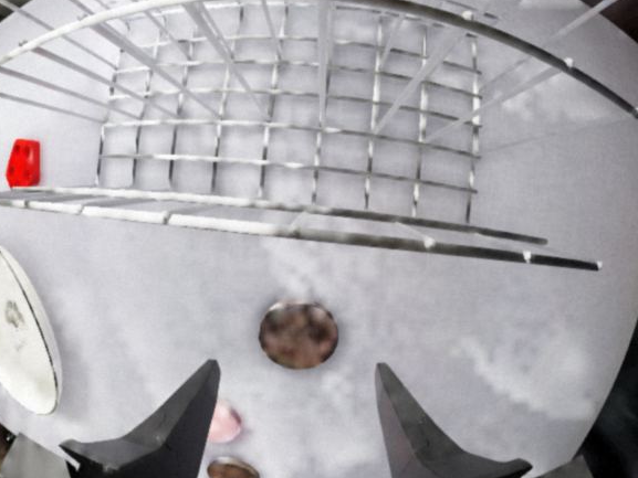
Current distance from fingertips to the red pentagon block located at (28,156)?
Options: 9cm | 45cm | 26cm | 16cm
26cm
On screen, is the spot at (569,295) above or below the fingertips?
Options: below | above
above
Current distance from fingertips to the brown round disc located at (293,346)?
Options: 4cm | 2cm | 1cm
4cm
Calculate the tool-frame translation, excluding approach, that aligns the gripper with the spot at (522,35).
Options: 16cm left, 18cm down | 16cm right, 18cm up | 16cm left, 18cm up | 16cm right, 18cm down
16cm right, 18cm up
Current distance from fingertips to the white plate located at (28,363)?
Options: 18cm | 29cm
29cm
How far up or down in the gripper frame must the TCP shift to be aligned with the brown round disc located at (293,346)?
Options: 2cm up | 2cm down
2cm down
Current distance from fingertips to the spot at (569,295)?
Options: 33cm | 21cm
21cm
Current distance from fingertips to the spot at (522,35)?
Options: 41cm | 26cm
26cm
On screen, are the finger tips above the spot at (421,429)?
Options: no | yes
yes
